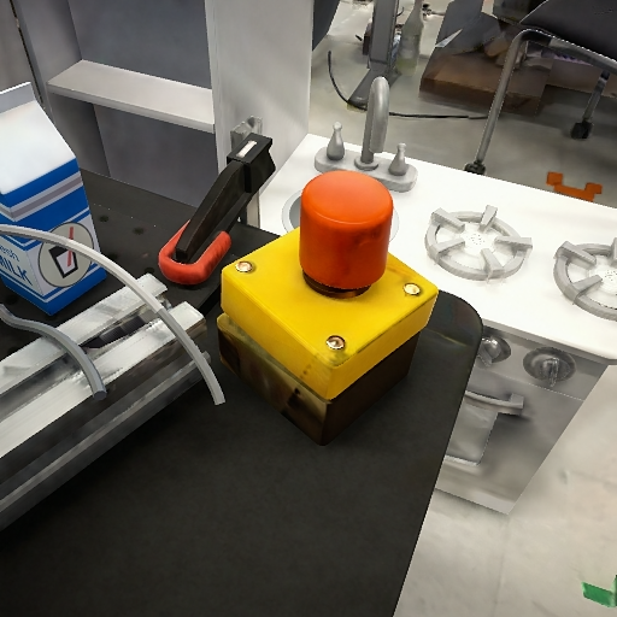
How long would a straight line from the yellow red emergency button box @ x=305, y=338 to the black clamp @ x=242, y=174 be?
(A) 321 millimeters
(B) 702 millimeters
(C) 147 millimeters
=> C
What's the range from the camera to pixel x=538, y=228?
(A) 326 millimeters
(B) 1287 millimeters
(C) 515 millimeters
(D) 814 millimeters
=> D
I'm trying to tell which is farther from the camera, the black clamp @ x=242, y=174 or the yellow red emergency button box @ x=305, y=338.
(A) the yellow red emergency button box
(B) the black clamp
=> B
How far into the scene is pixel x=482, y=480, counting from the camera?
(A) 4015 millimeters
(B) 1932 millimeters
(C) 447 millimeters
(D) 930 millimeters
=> D
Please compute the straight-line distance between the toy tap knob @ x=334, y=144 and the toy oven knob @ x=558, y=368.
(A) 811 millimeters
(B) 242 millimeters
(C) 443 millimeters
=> C
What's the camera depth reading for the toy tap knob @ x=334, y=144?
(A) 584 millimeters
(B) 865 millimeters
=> B
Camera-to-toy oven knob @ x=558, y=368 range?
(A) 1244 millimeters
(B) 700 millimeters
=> B
